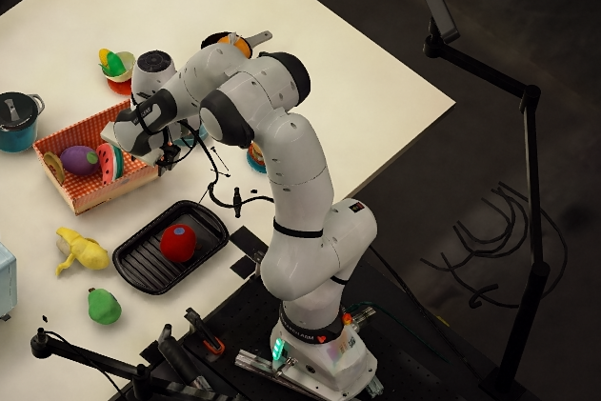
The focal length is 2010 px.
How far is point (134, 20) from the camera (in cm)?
470.2
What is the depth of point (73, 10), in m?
4.706
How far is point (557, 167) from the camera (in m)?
5.505
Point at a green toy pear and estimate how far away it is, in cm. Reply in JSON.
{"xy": [109, 310], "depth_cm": 415.4}
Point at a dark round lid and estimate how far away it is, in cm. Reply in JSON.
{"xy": [20, 114], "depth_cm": 439.9}
